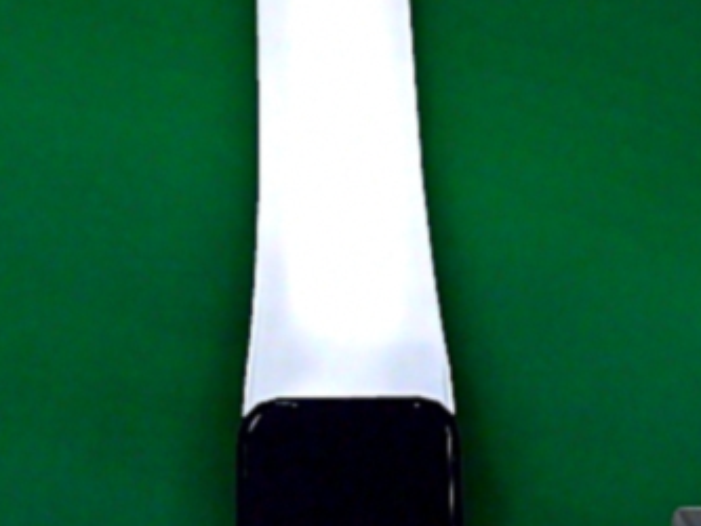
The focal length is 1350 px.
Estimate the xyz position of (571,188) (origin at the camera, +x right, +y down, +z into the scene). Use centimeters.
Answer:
(2.6, -0.9, 16.1)

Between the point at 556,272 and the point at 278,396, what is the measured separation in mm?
37

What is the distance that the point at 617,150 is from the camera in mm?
162

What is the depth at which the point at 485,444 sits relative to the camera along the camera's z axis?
154mm

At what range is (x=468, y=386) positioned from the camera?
0.156 metres

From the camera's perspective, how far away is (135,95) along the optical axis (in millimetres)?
164

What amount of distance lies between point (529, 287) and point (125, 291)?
0.156 ft

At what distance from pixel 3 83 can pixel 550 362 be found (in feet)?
0.243

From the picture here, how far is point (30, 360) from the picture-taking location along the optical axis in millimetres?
156

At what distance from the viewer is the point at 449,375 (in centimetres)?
14.9

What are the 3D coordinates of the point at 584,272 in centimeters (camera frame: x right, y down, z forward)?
(2.7, 0.1, 15.9)

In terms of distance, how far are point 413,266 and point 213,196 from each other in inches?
1.02

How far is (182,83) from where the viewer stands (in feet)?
0.539

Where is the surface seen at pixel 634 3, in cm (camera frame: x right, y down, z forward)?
(3.5, -3.2, 16.7)

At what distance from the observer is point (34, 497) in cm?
15.3

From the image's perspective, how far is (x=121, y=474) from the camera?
15.3 cm

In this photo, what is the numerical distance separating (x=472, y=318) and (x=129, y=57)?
0.053 metres
